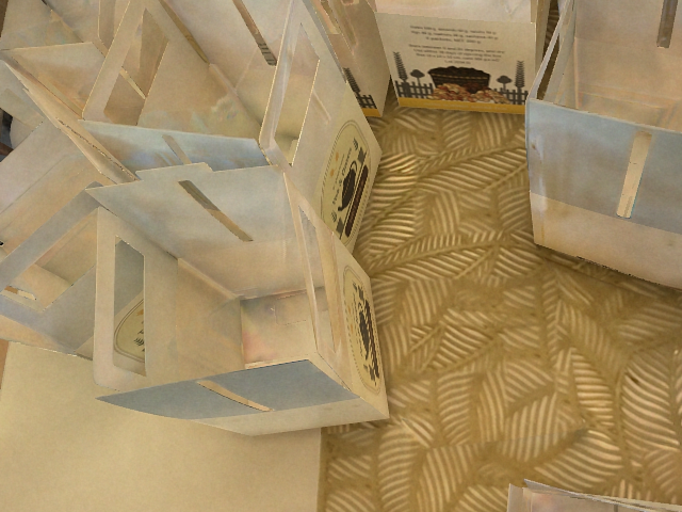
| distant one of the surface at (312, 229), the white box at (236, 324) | white box at (236, 324) |
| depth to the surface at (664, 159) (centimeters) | 35.7 |
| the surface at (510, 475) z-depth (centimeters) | 50.8 |
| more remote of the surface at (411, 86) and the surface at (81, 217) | surface at (411, 86) |
